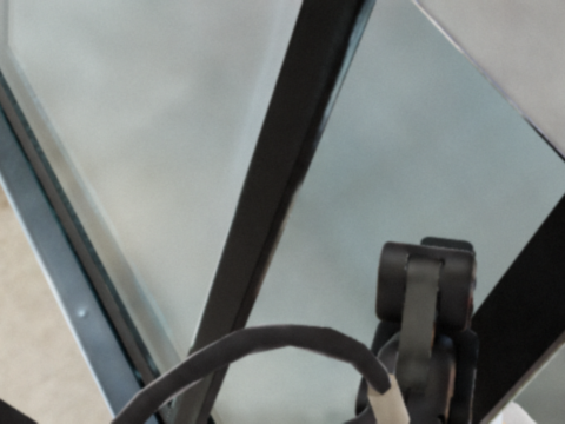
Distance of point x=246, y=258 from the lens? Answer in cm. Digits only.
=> 47
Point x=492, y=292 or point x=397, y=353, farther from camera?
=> point x=492, y=292
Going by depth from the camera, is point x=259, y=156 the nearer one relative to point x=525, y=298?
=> no
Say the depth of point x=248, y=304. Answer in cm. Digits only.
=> 49
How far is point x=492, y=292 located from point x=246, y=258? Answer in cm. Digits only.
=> 17
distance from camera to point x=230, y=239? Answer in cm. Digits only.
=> 48
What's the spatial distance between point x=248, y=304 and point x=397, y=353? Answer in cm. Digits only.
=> 26
